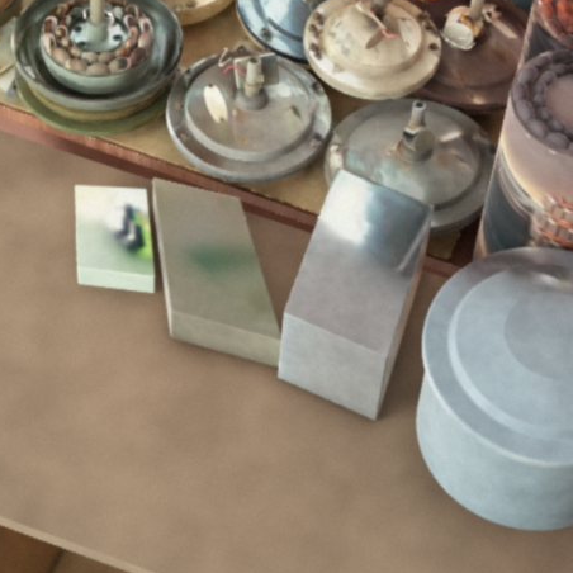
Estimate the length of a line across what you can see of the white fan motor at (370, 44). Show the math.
Physical size ~ 15.9 cm
Edges: (310, 65), (434, 24)
Apparent size = sqrt((434 - 310)**2 + (65 - 24)**2) = 131 px
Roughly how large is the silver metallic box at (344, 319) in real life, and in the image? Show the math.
Physical size ~ 22.9 cm
Edges: (321, 396), (385, 186)
Apparent size = sqrt((385 - 321)**2 + (396 - 186)**2) = 220 px
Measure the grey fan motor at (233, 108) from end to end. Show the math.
Physical size ~ 18.9 cm
Edges: (178, 78), (317, 154)
Apparent size = sqrt((317 - 178)**2 + (154 - 78)**2) = 158 px
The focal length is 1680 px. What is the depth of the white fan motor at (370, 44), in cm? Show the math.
Distance from the camera = focal length * physical size / apparent size = 1680 * 15.9 / 131 = 203.9 cm
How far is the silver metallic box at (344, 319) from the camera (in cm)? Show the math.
Distance from the camera = focal length * physical size / apparent size = 1680 * 22.9 / 220 = 174.9 cm
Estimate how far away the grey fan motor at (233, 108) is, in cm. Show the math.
Distance from the camera = focal length * physical size / apparent size = 1680 * 18.9 / 158 = 201.0 cm
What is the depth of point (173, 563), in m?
1.602
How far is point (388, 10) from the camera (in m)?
1.949
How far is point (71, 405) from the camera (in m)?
1.703
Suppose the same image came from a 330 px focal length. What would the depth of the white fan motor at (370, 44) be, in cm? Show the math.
Distance from the camera = focal length * physical size / apparent size = 330 * 15.9 / 131 = 40.1 cm
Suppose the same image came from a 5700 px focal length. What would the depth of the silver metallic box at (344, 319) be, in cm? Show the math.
Distance from the camera = focal length * physical size / apparent size = 5700 * 22.9 / 220 = 593.3 cm
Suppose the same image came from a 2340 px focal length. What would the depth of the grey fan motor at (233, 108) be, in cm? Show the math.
Distance from the camera = focal length * physical size / apparent size = 2340 * 18.9 / 158 = 279.9 cm
